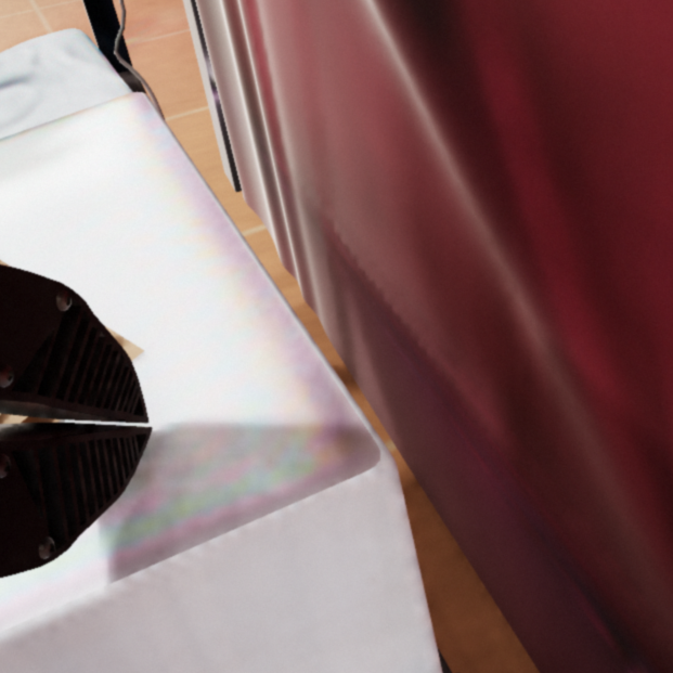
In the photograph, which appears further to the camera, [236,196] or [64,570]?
[236,196]

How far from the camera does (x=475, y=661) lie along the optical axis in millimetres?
731

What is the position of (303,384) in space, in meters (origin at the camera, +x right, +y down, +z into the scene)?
(-0.008, 0.013, 0.201)

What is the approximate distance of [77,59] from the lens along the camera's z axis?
31.36 inches

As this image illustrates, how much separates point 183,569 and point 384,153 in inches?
21.38

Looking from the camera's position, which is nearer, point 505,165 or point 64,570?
point 64,570

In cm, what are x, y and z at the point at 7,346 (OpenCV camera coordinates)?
(-5.5, 0.2, 13.0)

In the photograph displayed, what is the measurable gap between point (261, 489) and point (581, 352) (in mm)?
326

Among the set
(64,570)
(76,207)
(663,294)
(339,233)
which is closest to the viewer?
(64,570)

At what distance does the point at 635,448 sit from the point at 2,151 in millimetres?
369

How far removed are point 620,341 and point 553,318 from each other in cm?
5.4

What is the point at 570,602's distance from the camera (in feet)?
1.991

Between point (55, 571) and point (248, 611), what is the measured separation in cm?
4.9

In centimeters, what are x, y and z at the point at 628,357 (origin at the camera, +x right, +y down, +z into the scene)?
(16.9, 1.2, 42.5)

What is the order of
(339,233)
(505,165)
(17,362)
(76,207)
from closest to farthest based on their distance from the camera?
(17,362) < (76,207) < (505,165) < (339,233)

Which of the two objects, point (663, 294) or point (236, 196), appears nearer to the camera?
point (663, 294)

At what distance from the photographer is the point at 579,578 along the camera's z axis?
58.2cm

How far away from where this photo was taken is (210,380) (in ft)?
0.682

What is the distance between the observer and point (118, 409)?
16.9 centimetres

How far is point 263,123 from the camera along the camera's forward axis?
108.3 cm

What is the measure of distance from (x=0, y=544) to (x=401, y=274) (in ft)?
2.027

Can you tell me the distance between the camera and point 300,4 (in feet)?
2.425

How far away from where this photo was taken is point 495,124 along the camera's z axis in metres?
0.459
